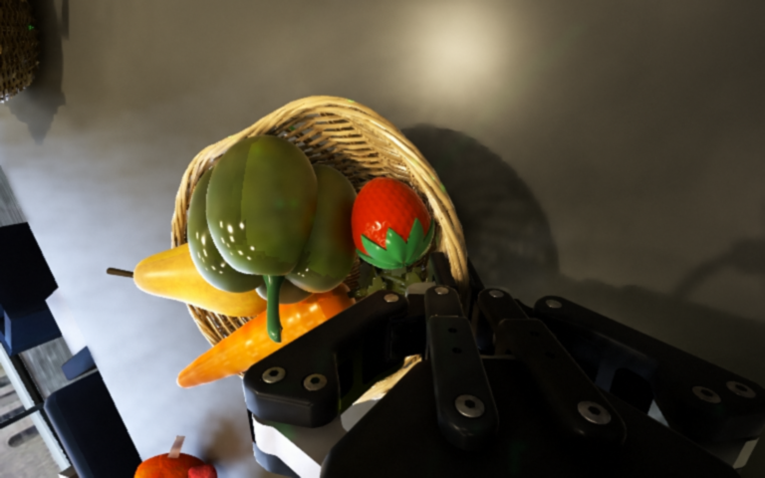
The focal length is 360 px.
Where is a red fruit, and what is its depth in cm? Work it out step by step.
Pixel: (392, 229)
Opposite edges: (392, 178), (392, 268)
Span in the image = 268 - 178 = 90 px
Actual span ~ 4.7 cm
Depth = focal length * actual span / span in the image = 360 * 4.7 / 90 = 18.8 cm
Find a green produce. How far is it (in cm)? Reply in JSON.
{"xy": [263, 234], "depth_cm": 15.6}
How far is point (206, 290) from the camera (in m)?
0.224
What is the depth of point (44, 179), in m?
0.529
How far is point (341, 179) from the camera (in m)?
0.201
